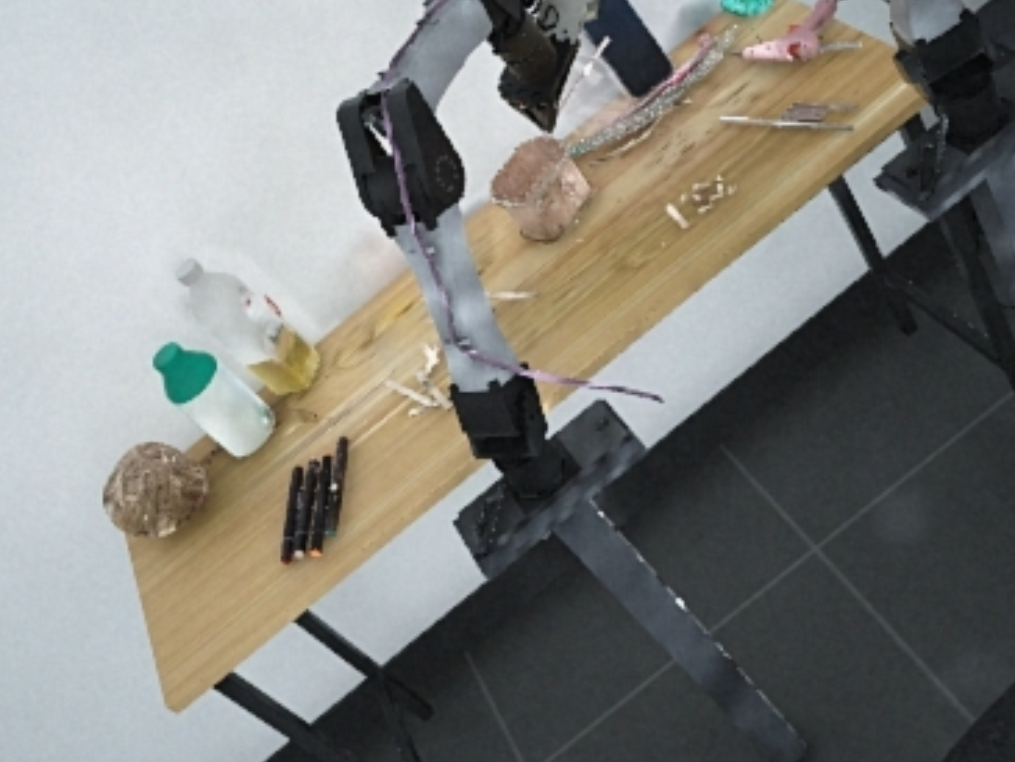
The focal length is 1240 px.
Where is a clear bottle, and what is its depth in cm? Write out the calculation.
Position in the image: (251, 332)
Endpoints: (200, 276), (308, 385)
Span in pixels = sqrt((308 - 200)**2 + (385 - 276)**2) = 153 px
Real span ~ 22.1 cm
Distance = focal length * real span / span in pixels = 1240 * 22.1 / 153 = 179.1 cm
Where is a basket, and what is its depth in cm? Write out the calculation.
Position in the image: (529, 179)
Endpoints: (511, 158), (575, 222)
Span in pixels = sqrt((575 - 511)**2 + (222 - 158)**2) = 91 px
Real span ~ 12.3 cm
Distance = focal length * real span / span in pixels = 1240 * 12.3 / 91 = 167.6 cm
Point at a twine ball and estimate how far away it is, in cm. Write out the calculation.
Position in the image: (165, 501)
Endpoints: (125, 533), (180, 451)
Span in pixels = sqrt((180 - 125)**2 + (533 - 451)**2) = 99 px
Real span ~ 12.9 cm
Distance = focal length * real span / span in pixels = 1240 * 12.9 / 99 = 161.6 cm
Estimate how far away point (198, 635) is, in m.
1.542
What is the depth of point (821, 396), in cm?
220.8
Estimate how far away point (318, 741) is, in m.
1.666
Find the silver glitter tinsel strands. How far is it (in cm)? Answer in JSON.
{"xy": [707, 62], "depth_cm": 170.8}
